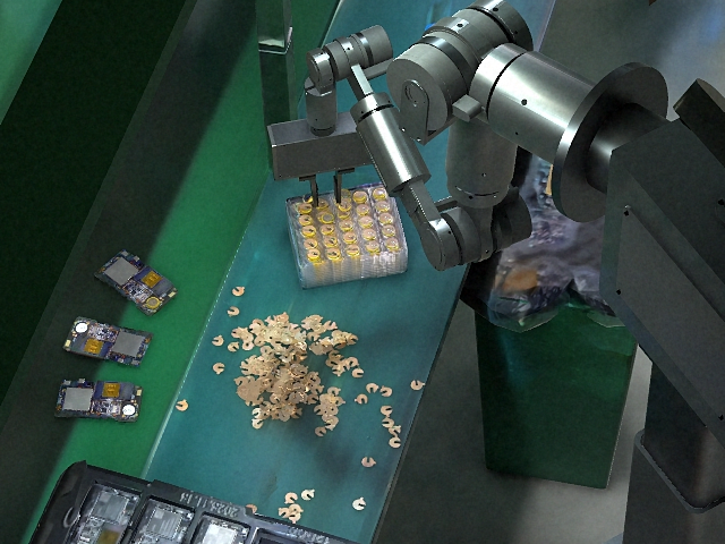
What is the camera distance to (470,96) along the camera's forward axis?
3261mm

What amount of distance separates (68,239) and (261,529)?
4.217 ft

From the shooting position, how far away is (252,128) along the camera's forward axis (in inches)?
165.30

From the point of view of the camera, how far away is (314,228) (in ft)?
13.049

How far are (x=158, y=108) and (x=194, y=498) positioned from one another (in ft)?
2.920

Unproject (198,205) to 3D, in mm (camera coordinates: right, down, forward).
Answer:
(-267, -108, 4102)

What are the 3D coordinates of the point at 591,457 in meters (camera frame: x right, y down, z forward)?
(0.411, 0.332, 4.506)

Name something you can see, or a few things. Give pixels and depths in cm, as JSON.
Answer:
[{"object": "dark circuit board", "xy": [73, 392], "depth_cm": 387.3}, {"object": "waste bin", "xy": [560, 426], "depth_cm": 444.5}]

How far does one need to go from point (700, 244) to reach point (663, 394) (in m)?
0.369

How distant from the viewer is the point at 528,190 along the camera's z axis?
4.259 m

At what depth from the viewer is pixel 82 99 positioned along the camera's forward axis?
2.442 m

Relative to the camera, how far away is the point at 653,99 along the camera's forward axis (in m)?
3.213

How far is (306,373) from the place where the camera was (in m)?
3.881

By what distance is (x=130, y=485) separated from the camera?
11.783 feet

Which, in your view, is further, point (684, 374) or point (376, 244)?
point (376, 244)

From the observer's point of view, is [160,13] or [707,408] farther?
[707,408]

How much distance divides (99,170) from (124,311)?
1601mm

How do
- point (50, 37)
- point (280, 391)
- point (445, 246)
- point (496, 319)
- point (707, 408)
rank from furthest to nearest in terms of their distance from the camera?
1. point (496, 319)
2. point (280, 391)
3. point (445, 246)
4. point (707, 408)
5. point (50, 37)
